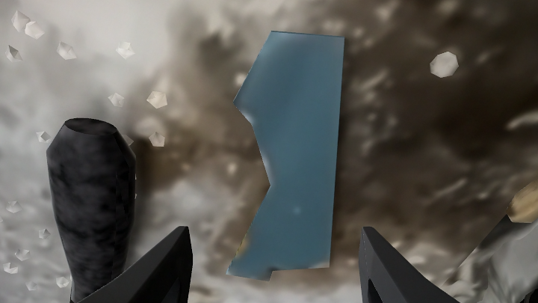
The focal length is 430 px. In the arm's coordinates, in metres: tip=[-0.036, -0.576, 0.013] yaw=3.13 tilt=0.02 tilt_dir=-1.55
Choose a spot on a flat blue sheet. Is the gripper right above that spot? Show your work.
Flat blue sheet: at (308, 81)
Where the gripper would land: (278, 154)
Gap right in the image ≈ 0.011 m
Gap up in the image ≈ 0.031 m
Image right, in the arm's axes = (cos(yaw), sin(yaw)) = (cos(3.13), sin(3.13)) = (-1.000, 0.012)
Image up, in the arm's axes = (-sin(yaw), cos(yaw)) = (-0.012, -1.000)
Move = gap right × image right + gap up × image up = 0.011 × (-1.000, 0.012) + 0.031 × (-0.012, -1.000) = (-0.011, -0.031) m
Target = tip + move = (-0.036, -0.576) + (-0.011, -0.031) = (-0.047, -0.607) m
Length of the move = √((-0.011)² + (-0.031)²) = 0.033 m
Lined up (within 0.02 m)? 0.033 ≥ 0.02, so no
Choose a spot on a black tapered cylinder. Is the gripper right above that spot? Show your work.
Black tapered cylinder: at (79, 181)
Where the gripper would land: (278, 154)
Gap right in the image ≈ -0.071 m
Gap up in the image ≈ 0.001 m
Image right, in the arm's axes = (cos(yaw), sin(yaw)) = (cos(3.13), sin(3.13)) = (-1.000, 0.012)
Image up, in the arm's axes = (-sin(yaw), cos(yaw)) = (-0.012, -1.000)
Move = gap right × image right + gap up × image up = -0.071 × (-1.000, 0.012) + 0.001 × (-0.012, -1.000) = (0.071, -0.002) m
Target = tip + move = (-0.036, -0.576) + (0.071, -0.002) = (0.035, -0.578) m
Length of the move = √(0.071² + (-0.002)²) = 0.071 m
Lined up (within 0.02 m)? 0.071 ≥ 0.02, so no
